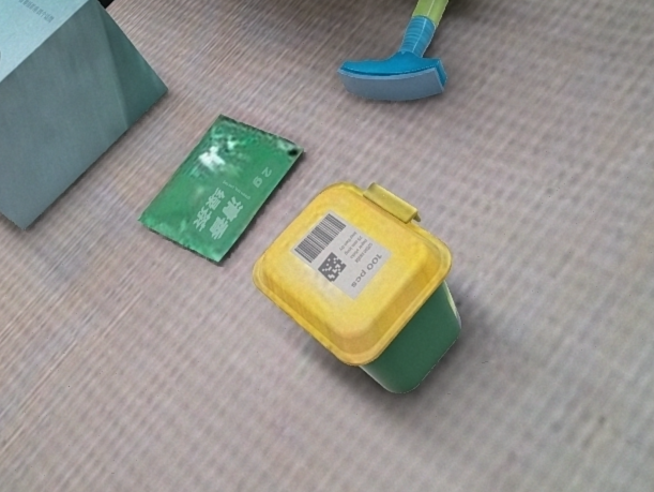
<question>Is the green flat packet at (214,205) at less than 20 centimeters from the camera? Format: JSON</question>
<answer>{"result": false}</answer>
<question>What's the range from the camera to the point at (636,70)? (in cm) Format: JSON</question>
<answer>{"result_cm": 44.8}</answer>
<question>Could you work out the distance between the point at (621,209) and the green flat packet at (214,205)? (in cm) Format: JSON</question>
<answer>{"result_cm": 25.7}</answer>
<question>How far does the point at (153,309) lie from the point of view of this shot? (in cm) Format: JSON</question>
<answer>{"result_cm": 49.6}</answer>
<question>Calculate the distance from the point at (153,309) to the point at (489,256). (in cm) Format: JSON</question>
<answer>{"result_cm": 22.0}</answer>
<question>The point at (325,157) further away than the point at (621,209)? Format: JSON</question>
<answer>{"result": true}</answer>
<question>How far would I have to move to get from the point at (207,159) to the point at (636,70) in a straight line? (in cm) Format: JSON</question>
<answer>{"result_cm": 28.8}</answer>
